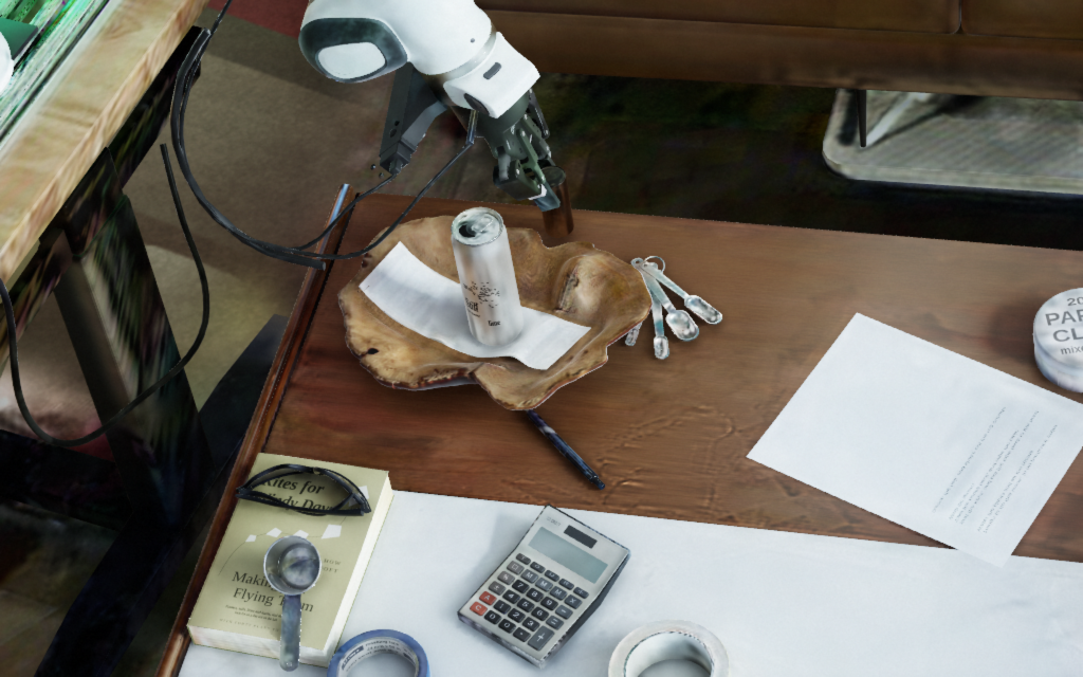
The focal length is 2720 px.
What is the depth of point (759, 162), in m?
3.491
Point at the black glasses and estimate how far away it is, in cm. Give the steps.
Location: (276, 473)
Edges: (250, 478), (367, 502)
Size in pixels = sqrt((367 - 250)**2 + (502 - 478)**2) = 119 px
Real size ~ 12.0 cm
Depth = focal length * real size / size in pixels = 2720 * 12.0 / 119 = 274.3 cm
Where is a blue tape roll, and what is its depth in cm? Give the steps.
Location: (341, 660)
Edges: (335, 653), (426, 653)
Size in pixels = 426 - 335 = 91 px
Real size ~ 8.6 cm
Depth = focal length * real size / size in pixels = 2720 * 8.6 / 91 = 257.1 cm
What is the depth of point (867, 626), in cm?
250.5
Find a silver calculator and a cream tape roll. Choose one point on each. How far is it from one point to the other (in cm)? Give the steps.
Silver calculator: pixel (551, 607), depth ~ 254.5 cm
Cream tape roll: pixel (655, 645), depth ~ 248.9 cm
Offset across the image ~ 9.9 cm
Depth offset = 254.5 - 248.9 = 5.6 cm
Total distance = sqrt(offset across the image**2 + depth offset**2) = sqrt(9.9**2 + 5.6**2) = 11.4 cm
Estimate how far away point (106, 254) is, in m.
2.738
